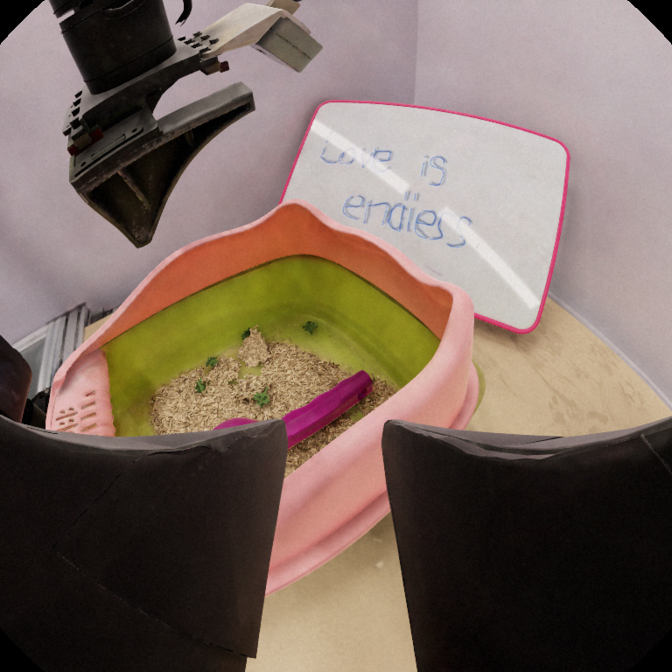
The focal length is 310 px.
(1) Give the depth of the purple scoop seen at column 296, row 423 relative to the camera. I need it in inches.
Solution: 9.9in
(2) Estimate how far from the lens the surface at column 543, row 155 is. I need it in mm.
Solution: 310mm
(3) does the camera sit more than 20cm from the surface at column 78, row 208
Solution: Yes
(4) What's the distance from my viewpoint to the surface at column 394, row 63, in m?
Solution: 0.441m
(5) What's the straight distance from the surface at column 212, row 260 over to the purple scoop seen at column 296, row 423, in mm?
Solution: 181mm
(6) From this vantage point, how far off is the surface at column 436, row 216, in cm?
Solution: 37.5cm
